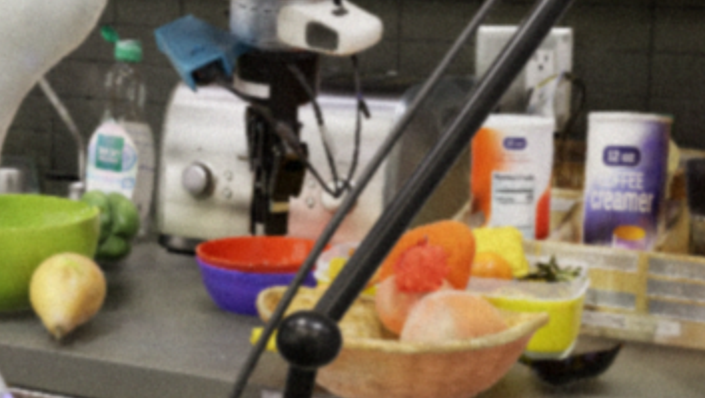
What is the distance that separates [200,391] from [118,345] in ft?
0.393

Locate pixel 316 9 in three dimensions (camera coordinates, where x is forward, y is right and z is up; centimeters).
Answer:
(134.8, -3.1, 16.2)

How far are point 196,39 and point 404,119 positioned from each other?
2.469 ft

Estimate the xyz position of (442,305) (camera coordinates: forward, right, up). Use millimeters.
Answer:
(1214, 69, -81)

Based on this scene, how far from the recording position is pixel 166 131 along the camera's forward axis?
1677 millimetres

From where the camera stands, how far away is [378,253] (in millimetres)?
627

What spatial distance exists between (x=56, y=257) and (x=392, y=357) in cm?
39.6

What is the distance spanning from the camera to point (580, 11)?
1745mm

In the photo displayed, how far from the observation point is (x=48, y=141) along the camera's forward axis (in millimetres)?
2075

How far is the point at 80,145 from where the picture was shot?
191.3cm

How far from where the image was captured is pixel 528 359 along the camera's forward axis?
1.303 m

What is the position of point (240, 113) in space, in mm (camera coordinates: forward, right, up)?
(1638, -116, 89)

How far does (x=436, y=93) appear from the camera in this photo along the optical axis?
1.602 metres

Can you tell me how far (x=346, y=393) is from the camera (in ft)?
3.972

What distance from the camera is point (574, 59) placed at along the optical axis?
1.756 metres
